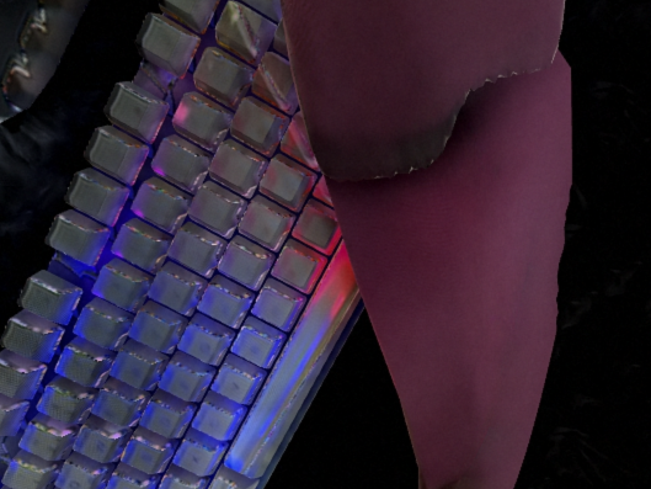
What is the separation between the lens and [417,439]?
171 mm

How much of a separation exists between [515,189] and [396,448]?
133 mm

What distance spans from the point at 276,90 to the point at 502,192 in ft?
0.321

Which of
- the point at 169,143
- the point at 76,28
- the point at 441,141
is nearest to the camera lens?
the point at 441,141

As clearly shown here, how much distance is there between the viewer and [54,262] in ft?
0.683

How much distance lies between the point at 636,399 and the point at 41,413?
0.273 m

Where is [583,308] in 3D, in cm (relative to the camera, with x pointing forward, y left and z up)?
(19.7, -12.1, -3.0)

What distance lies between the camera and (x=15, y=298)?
23.5cm

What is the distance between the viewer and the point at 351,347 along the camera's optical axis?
8.48 inches

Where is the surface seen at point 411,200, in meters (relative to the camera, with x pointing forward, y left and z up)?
(0.171, -0.034, 0.016)

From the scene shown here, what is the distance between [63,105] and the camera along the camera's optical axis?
0.225m

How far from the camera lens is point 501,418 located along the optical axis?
0.578 feet

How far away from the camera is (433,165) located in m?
0.171

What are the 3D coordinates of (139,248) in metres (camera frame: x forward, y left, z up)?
(0.193, 0.074, -0.002)

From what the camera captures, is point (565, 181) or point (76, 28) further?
point (76, 28)

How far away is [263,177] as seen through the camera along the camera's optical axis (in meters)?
0.187

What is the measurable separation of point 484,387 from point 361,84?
120 mm

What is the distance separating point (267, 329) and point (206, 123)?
0.087 metres

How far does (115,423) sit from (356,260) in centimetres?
12.7

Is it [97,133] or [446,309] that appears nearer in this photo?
[446,309]

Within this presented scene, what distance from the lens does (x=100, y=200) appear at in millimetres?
192

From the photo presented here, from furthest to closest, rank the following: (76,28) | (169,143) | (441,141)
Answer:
(76,28)
(169,143)
(441,141)

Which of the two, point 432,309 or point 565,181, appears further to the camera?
point 565,181
